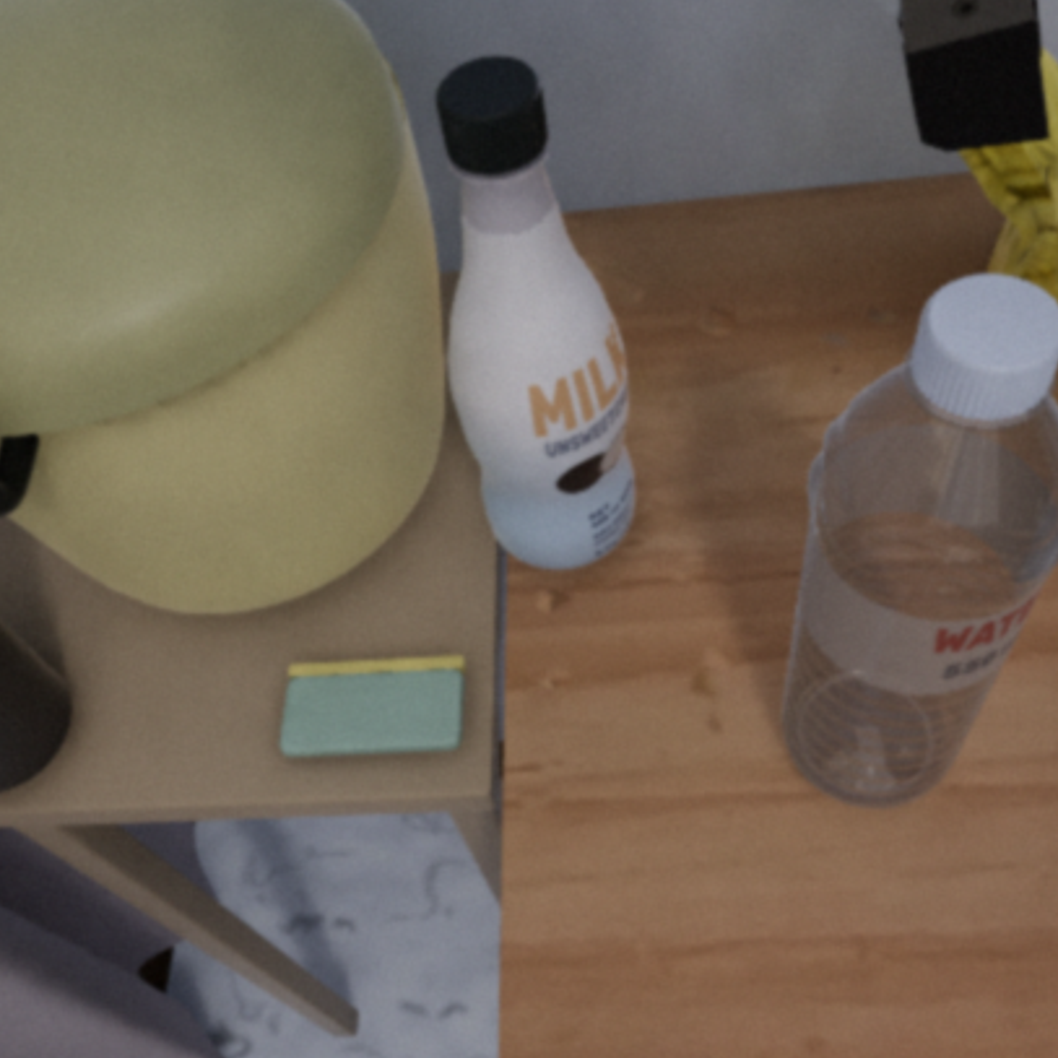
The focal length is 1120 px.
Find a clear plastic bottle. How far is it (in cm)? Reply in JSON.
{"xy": [960, 495], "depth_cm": 26.2}
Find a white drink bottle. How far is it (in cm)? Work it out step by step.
Pixel: (523, 427)
Opposite edges: (449, 372), (623, 344)
Size in the image = √((623 - 449)² + (372 - 344)²) = 176 px
Actual size ≈ 6.4 cm
Distance from the camera = focal length · actual size / size in the image = 1120 · 6.4 / 176 = 40.7 cm
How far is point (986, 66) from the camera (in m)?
0.20
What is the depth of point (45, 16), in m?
0.38
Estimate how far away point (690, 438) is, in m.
0.53
